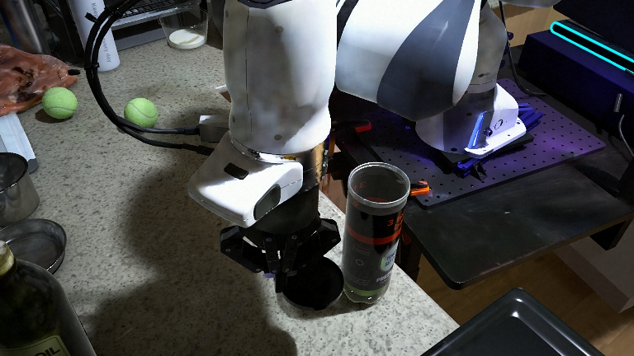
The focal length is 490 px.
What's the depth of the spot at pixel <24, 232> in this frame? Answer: Roughly 788 mm
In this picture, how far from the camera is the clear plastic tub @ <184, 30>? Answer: Roughly 1236 mm
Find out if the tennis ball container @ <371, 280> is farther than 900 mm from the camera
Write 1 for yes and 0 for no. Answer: 0
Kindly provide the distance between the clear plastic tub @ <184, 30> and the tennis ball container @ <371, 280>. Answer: Roughly 869 mm
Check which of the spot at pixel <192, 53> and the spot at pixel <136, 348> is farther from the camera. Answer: The spot at pixel <192, 53>
